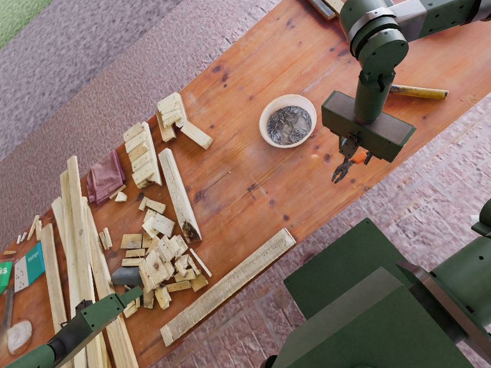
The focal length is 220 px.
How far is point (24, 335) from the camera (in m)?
0.788
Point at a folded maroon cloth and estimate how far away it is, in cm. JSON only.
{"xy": [100, 184], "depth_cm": 88.6}
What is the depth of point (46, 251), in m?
0.875
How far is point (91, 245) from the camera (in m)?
0.792
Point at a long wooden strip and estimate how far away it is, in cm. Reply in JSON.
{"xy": [274, 244], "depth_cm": 59.6}
